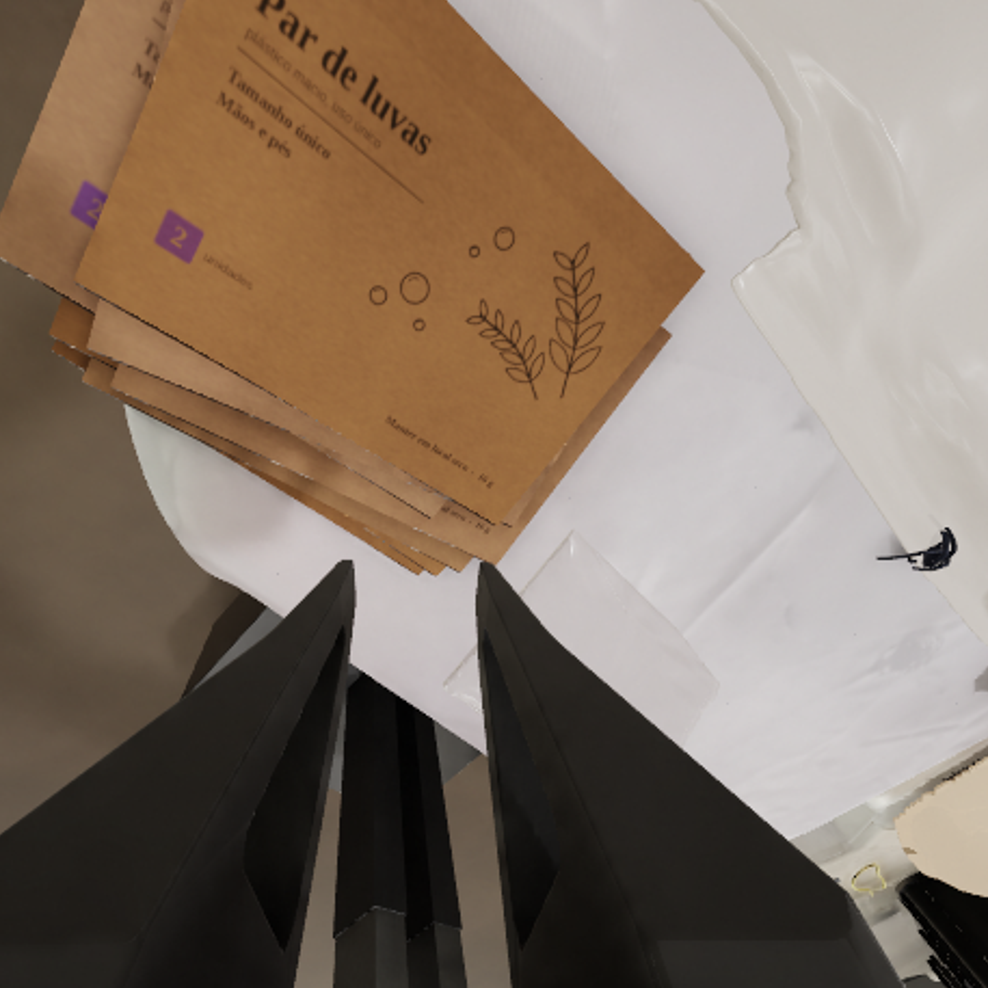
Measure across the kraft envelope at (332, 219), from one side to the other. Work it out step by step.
Real span ~ 12.7 cm
Edges: (216, 362), (481, 38)
Span in the image = sqrt((481 - 216)**2 + (362 - 38)**2) = 419 px
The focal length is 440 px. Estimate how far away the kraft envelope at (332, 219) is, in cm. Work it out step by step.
Depth = focal length * real span / span in the image = 440 * 12.7 / 419 = 13.3 cm
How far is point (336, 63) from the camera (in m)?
0.124
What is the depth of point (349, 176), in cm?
13.6
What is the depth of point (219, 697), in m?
0.056
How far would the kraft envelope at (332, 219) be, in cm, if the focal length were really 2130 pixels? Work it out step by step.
Depth = focal length * real span / span in the image = 2130 * 12.7 / 419 = 64.6 cm
